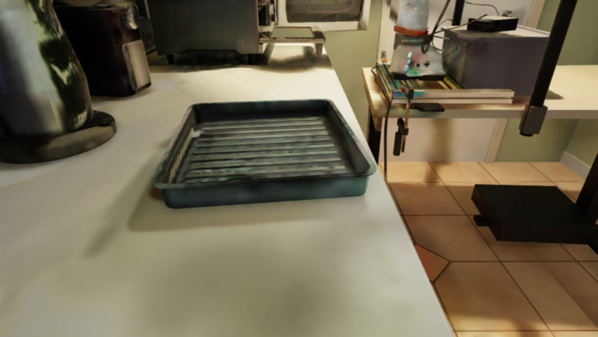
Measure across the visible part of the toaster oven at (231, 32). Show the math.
Real size ≈ 50.7 cm
Edges: (153, 32), (322, 32)
Apparent size = 322 − 153 = 169 px
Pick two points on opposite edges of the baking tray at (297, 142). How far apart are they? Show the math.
Real size ≈ 24.6 cm
Edges: (162, 157), (361, 144)
Apparent size = √((361 − 162)² + (157 − 144)²) = 199 px
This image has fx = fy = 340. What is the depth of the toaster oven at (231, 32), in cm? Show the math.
Depth = focal length × real size / apparent size = 340 × 50.7 / 169 = 102.0 cm
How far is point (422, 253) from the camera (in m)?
1.620
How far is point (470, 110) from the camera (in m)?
1.092
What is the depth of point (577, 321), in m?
1.295
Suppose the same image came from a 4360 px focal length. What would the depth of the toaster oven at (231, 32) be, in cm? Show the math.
Depth = focal length × real size / apparent size = 4360 × 50.7 / 169 = 1308.0 cm
